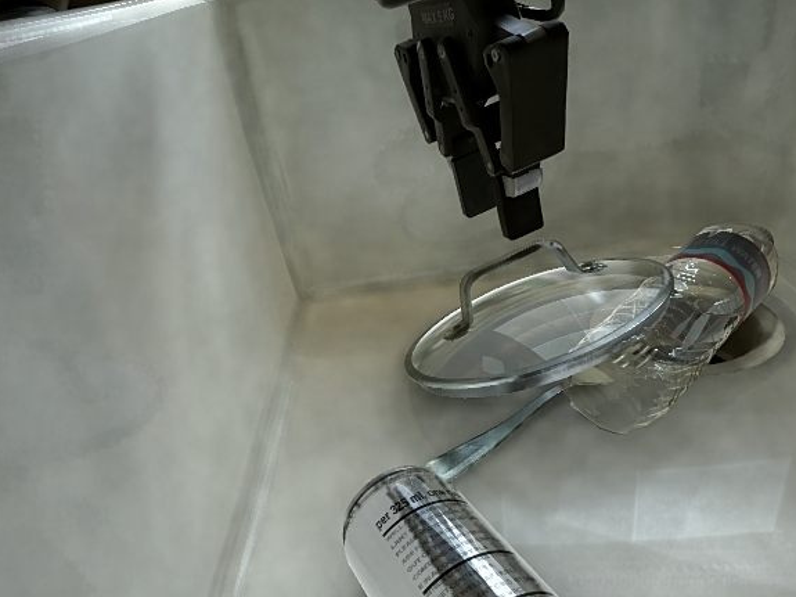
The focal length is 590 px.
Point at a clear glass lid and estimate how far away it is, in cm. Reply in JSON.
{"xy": [600, 301], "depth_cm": 32.5}
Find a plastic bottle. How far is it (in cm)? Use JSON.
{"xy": [702, 324], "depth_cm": 31.9}
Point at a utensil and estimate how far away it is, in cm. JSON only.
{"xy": [483, 445], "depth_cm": 33.0}
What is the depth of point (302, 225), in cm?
49.3
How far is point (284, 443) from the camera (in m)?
0.37
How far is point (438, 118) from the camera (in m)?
0.32
